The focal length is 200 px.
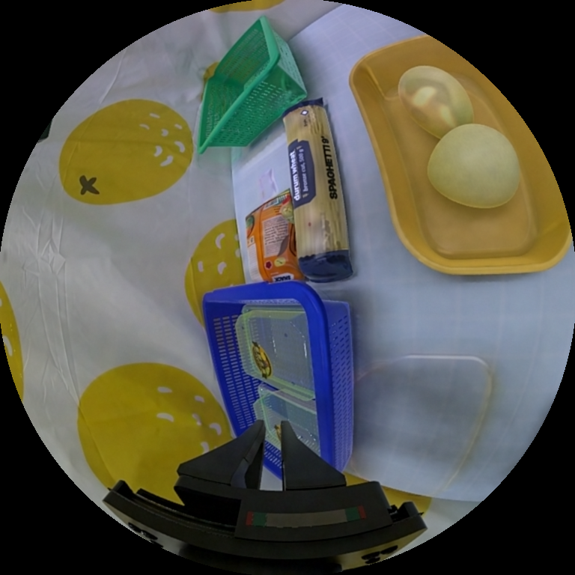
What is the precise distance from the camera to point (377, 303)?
215 mm

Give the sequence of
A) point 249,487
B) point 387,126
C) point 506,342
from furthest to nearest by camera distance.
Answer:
point 387,126 > point 506,342 > point 249,487

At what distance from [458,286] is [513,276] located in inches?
2.50

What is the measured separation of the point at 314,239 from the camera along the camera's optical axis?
22.0 centimetres

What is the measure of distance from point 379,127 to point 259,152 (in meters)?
0.282

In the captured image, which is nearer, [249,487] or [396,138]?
[249,487]

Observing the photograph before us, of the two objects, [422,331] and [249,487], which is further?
[422,331]

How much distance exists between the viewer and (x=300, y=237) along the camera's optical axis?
235 mm

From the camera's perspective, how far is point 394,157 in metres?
0.141

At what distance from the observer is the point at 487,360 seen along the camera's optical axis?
12.0 centimetres

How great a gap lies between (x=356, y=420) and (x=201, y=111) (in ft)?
2.298

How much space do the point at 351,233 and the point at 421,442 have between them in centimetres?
29.8

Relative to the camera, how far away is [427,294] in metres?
0.171

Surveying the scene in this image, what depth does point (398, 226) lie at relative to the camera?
128 mm

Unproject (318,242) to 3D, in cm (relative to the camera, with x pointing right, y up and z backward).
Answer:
(3.5, 5.1, -21.8)

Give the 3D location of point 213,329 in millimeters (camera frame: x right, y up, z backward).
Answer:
(-132, -73, -331)

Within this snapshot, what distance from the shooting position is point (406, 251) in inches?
7.23
